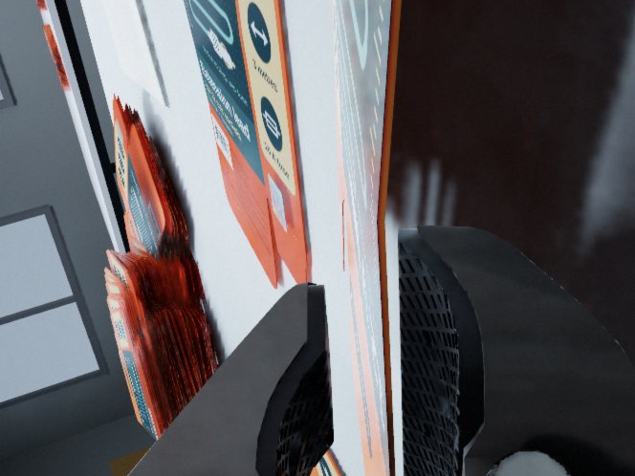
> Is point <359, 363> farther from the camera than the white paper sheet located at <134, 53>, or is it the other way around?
white paper sheet located at <134, 53>
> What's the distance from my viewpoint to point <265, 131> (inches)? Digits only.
14.2
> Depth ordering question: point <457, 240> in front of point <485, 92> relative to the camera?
yes
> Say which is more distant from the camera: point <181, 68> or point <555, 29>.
point <181, 68>
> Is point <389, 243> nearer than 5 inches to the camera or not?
no
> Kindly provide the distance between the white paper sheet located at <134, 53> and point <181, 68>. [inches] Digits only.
9.1
